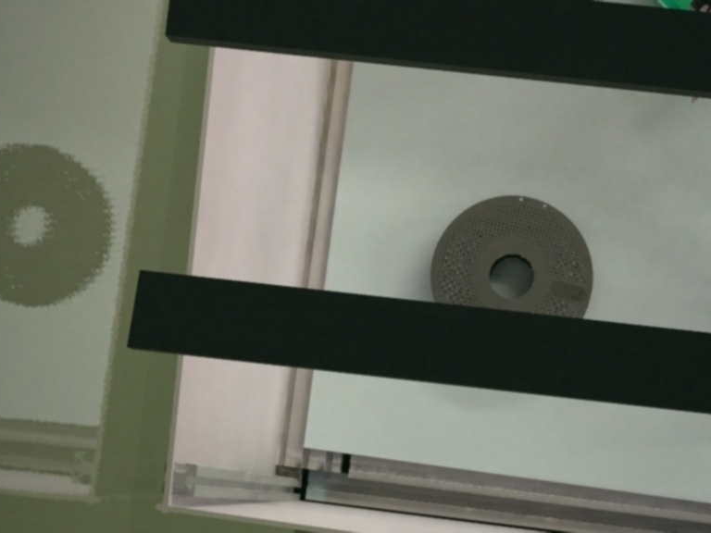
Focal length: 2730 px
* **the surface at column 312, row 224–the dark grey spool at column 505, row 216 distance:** 0.25 meters.
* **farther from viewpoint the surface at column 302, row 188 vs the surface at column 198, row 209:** The surface at column 302, row 188.
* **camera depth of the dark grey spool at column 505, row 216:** 3.45 meters.
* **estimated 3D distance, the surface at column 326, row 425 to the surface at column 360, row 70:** 0.45 meters.
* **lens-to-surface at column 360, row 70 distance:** 3.48 meters.
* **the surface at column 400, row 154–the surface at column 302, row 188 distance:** 0.16 meters.
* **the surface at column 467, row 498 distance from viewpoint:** 3.47 meters.
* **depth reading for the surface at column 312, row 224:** 3.49 meters.
